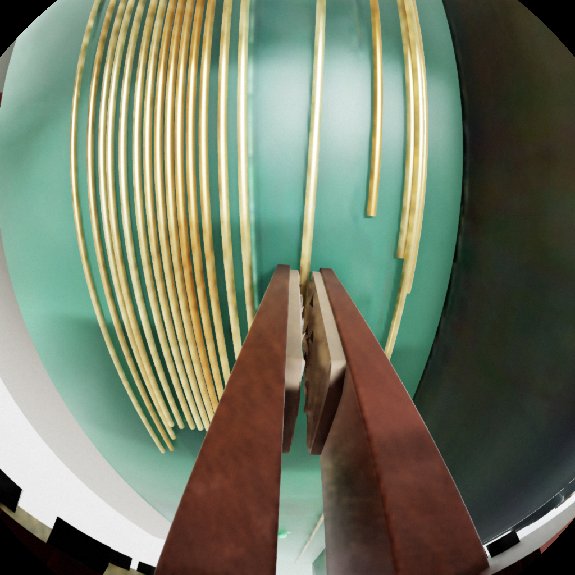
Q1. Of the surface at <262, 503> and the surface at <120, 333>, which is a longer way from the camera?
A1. The surface at <120, 333>.

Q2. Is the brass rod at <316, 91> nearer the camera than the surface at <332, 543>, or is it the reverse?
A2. The surface at <332, 543>.

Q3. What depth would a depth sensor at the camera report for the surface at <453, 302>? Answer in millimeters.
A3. 63 millimetres.

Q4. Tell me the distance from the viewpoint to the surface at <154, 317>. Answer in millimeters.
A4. 71 millimetres.

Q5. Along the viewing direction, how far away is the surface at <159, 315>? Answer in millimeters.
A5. 71 millimetres.

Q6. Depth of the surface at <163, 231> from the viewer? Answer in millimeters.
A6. 61 millimetres.

